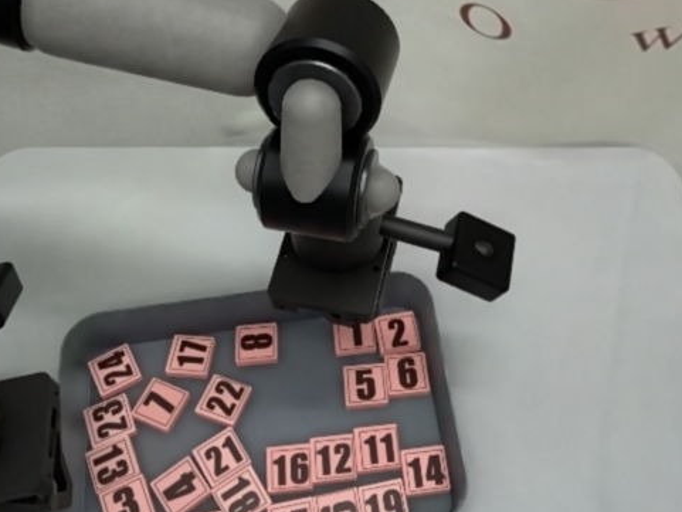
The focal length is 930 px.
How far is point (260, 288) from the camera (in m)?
0.734
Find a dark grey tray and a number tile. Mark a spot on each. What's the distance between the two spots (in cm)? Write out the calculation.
Dark grey tray: at (299, 416), depth ≈ 66.2 cm
Number tile: at (105, 460), depth ≈ 63.5 cm
Offset in the image plane ≈ 13.0 cm
Depth offset = 66.2 − 63.5 = 2.7 cm
Straight-line distance = √(offset in the image plane² + depth offset²) = √(13.0² + 2.7²) = 13.3 cm
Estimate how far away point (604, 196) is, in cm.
79.6
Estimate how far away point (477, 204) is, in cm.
78.8
